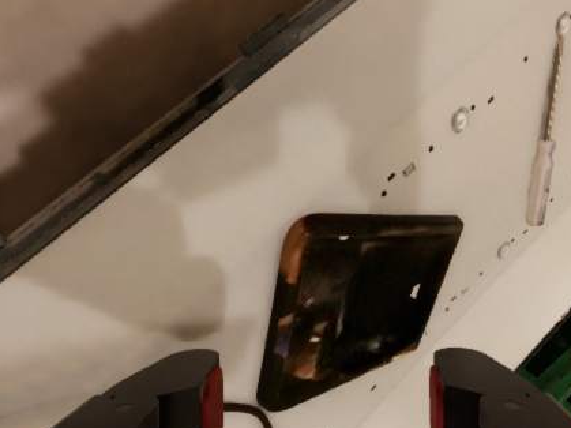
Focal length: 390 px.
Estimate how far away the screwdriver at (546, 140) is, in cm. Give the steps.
Real size ~ 16.1 cm
Edge pixels: (534, 226), (561, 36)
Size in pixels = sqrt((561 - 534)**2 + (226 - 36)**2) = 192 px
Depth = focal length * real size / size in pixels = 390 * 16.1 / 192 = 32.7 cm
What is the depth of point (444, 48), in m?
0.246
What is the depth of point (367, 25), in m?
0.191
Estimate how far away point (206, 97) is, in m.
0.158
